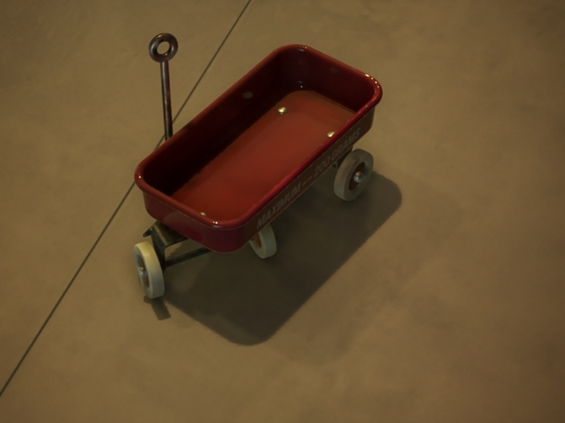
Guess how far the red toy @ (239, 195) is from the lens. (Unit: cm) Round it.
66

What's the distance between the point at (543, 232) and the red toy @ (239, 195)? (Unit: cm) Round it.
12

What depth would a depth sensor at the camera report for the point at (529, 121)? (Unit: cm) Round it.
73

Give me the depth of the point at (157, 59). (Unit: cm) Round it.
65

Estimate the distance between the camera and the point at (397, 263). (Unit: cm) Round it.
67

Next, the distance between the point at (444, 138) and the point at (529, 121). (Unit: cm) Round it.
4

